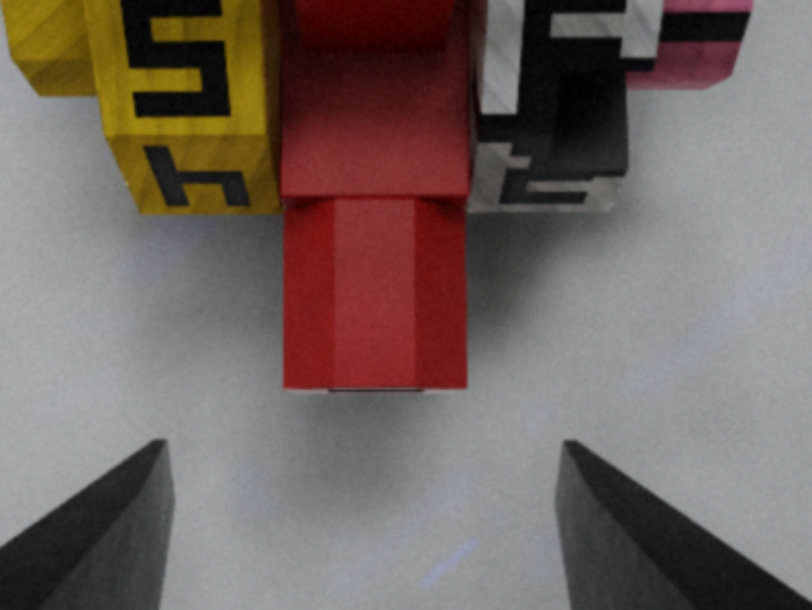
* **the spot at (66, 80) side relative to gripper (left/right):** left
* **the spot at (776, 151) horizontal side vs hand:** right
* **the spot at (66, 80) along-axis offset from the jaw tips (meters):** 0.045
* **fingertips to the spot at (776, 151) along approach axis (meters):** 0.071
